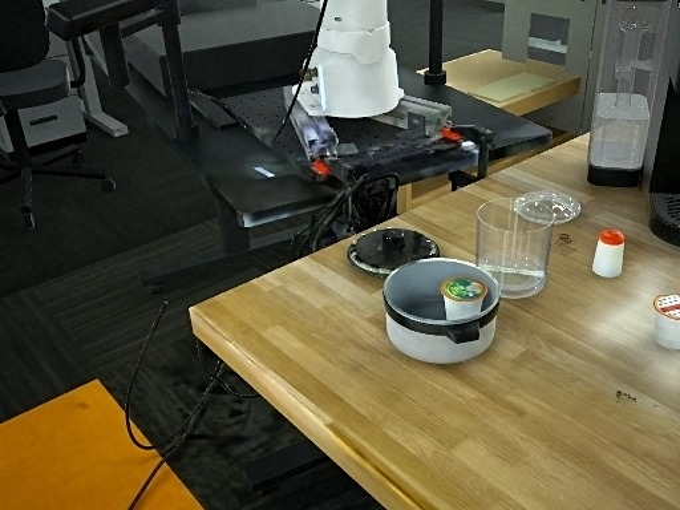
The water tank seen at (634, 49) and the spot at pixel (486, 193): distance? (Unit: mm)
=> Straight line: 285 millimetres.
If I drew a straight line from the pot seen at (424, 307) to the spot at pixel (458, 484), how long would it be? (Unit: mm)
=> Estimated: 264 millimetres.
Tell me if the clear container seen at (509, 226) is beyond 1600 millimetres from the camera. True or false?
=> false
Camera-to-water tank seen at (634, 49) range? (Unit: mm)
=> Maybe 998 millimetres.
The spot at pixel (486, 193) — depth? (Unit: mm)
=> 1113 millimetres.
Using depth, how far is the small white bottle seen at (604, 263) from the clear container seen at (509, 226)? (Unit: mm)
=> It comes to 123 millimetres.
